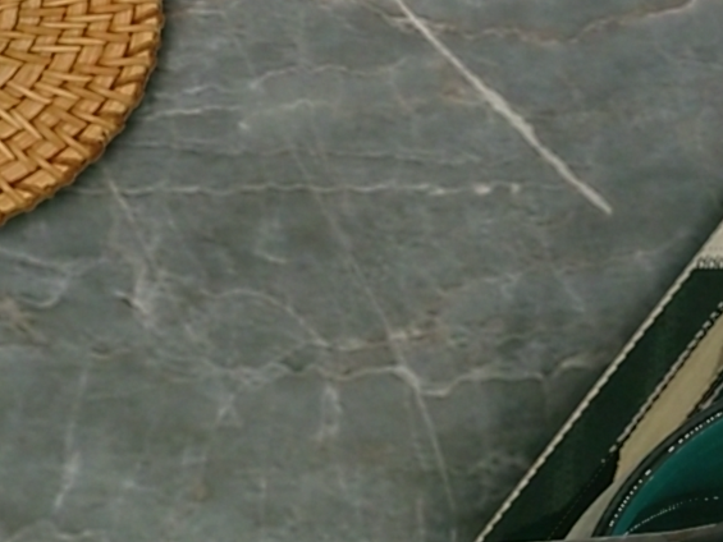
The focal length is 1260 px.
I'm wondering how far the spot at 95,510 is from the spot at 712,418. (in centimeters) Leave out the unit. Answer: 13.0
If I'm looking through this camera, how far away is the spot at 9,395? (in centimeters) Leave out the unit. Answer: 25.4
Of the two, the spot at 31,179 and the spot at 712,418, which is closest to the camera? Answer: spot at 712,418
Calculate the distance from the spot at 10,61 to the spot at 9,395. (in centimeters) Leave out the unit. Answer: 7.2
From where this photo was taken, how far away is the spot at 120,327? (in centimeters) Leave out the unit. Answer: 26.1
